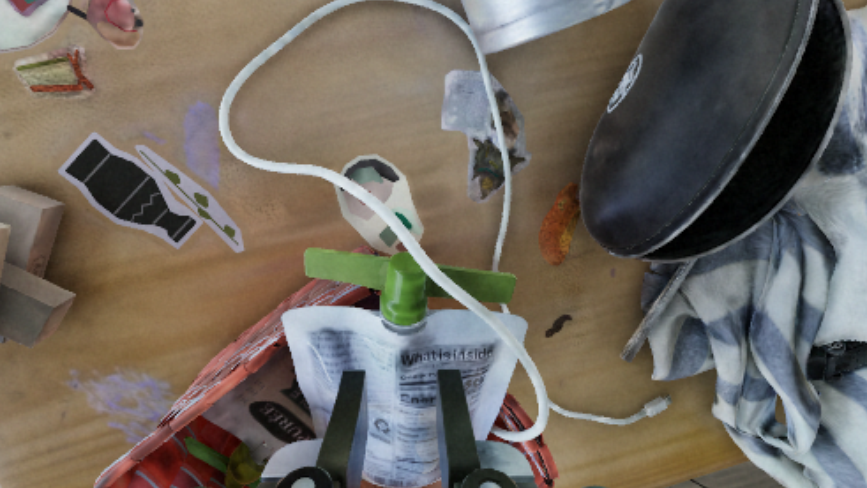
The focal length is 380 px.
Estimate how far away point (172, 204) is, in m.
0.200
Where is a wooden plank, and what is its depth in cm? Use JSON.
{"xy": [18, 310], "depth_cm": 17.2}
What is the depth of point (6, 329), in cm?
17.3
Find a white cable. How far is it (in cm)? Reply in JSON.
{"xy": [539, 386], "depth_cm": 13.2}
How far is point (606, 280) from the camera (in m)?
0.247
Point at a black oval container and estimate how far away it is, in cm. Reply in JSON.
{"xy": [777, 52], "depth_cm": 14.0}
